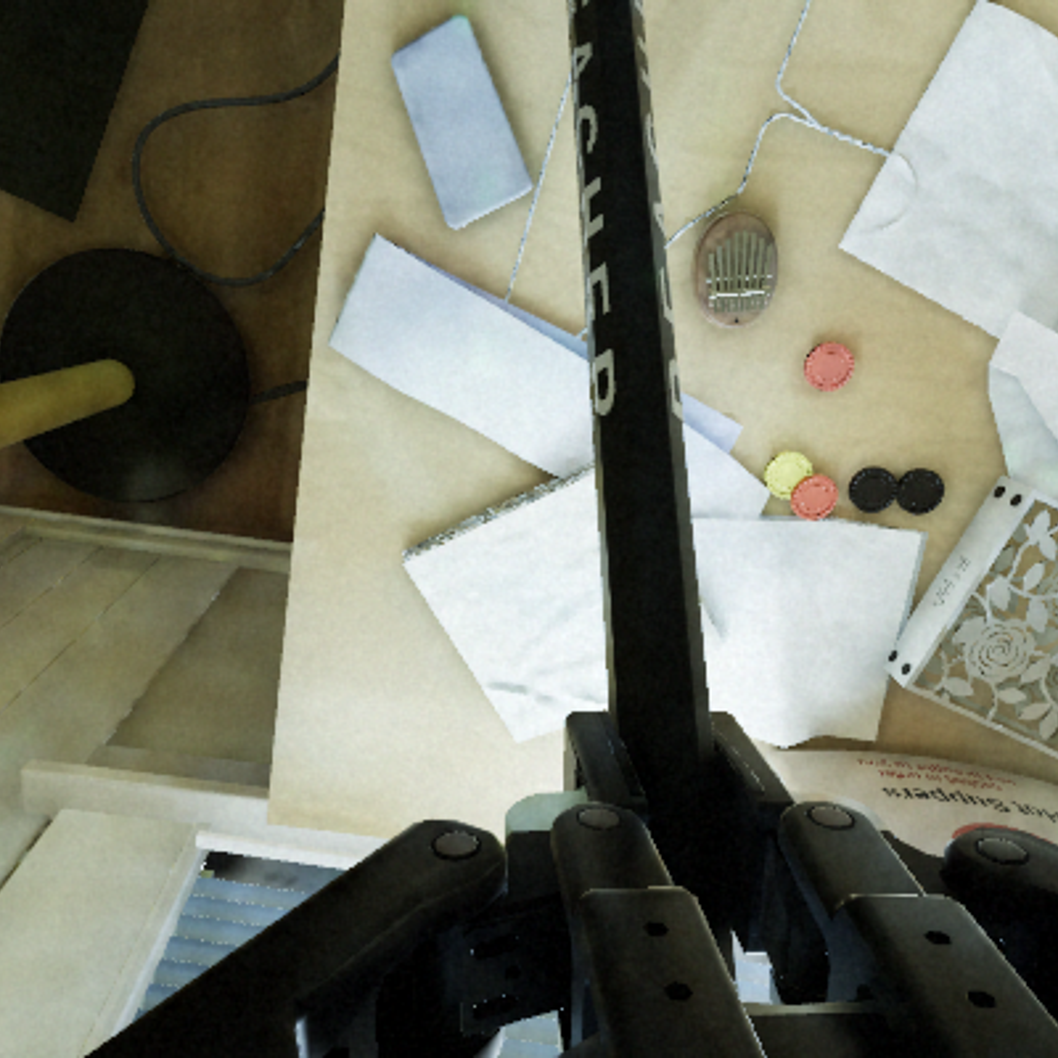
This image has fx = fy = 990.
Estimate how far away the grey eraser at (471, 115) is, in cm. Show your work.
Real span ≈ 5.6 cm
Edge pixels: (415, 137), (502, 104)
Apparent span = sqrt((502 - 415)^2 + (137 - 104)^2) = 93 px
Distance from the camera = focal length * real span / apparent span = 990 * 5.6 / 93 = 59.6 cm
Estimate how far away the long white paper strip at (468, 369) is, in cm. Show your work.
Real span ≈ 7.4 cm
Edge pixels: (442, 412), (503, 312)
Apparent span = sqrt((503 - 442)^2 + (412 - 312)^2) = 117 px
Distance from the camera = focal length * real span / apparent span = 990 * 7.4 / 117 = 62.6 cm
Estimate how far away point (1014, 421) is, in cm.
65.4
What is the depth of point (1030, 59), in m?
0.594
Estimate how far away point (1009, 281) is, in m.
0.637
